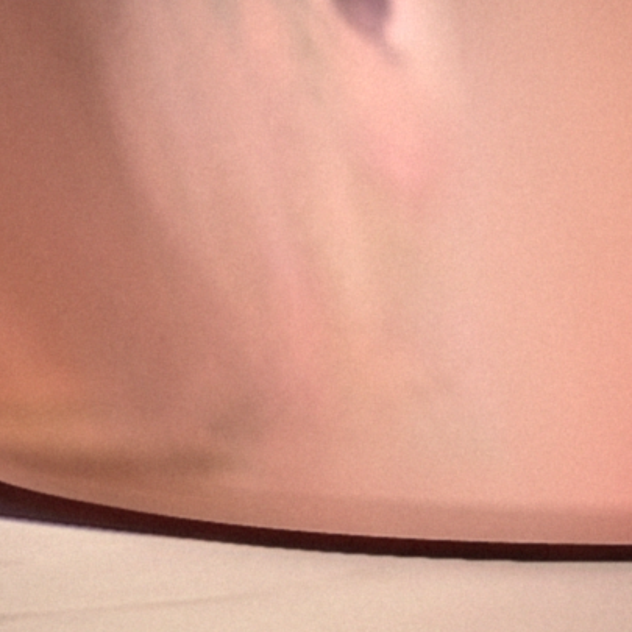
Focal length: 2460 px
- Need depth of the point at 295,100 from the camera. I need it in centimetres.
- 37.5 centimetres
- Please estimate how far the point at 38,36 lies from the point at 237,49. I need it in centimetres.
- 3.8 centimetres
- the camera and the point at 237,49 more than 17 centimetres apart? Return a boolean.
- true
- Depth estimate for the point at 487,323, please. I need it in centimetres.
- 37.9 centimetres
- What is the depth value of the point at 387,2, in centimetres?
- 36.2 centimetres
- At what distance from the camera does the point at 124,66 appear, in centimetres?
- 38.7 centimetres
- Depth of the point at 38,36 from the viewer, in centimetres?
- 39.5 centimetres
